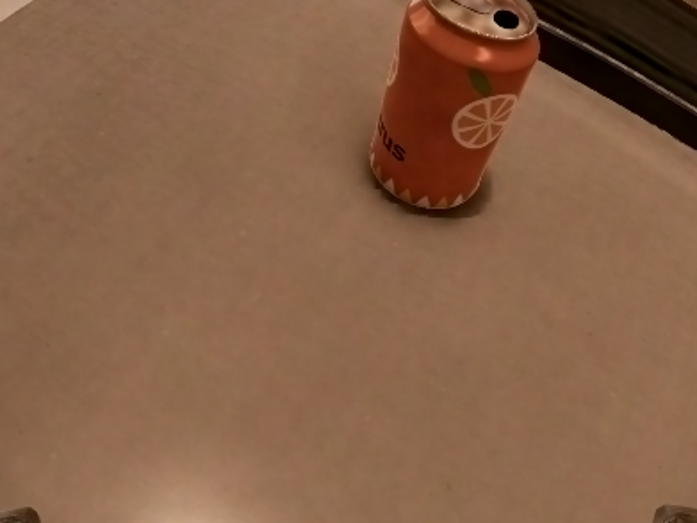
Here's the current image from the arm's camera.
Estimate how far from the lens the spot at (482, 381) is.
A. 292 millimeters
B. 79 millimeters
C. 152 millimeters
A.
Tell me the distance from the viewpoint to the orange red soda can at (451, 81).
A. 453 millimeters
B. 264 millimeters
B.
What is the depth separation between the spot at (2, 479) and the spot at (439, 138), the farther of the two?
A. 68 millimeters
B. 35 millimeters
A.
